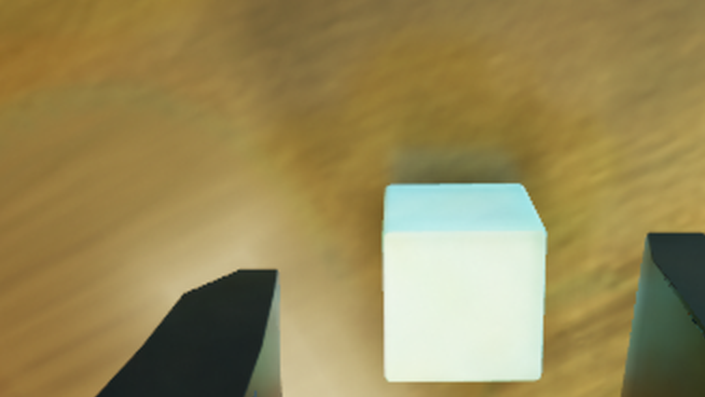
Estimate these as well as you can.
In camera coordinates, the small cube at pixel (466, 266) has a depth of 11.5 cm.
The segment joining the point at (494, 214) and the small cube at pixel (466, 266) has a length of 1.0 cm.
The Euclidean distance from the point at (484, 216) to the point at (305, 171) measures 3.3 cm.
The distance separating the point at (475, 393) and the point at (490, 210) is roughly 4.2 cm.
Looking at the point at (628, 316) and the point at (173, 326), the camera sits closer to the point at (173, 326).
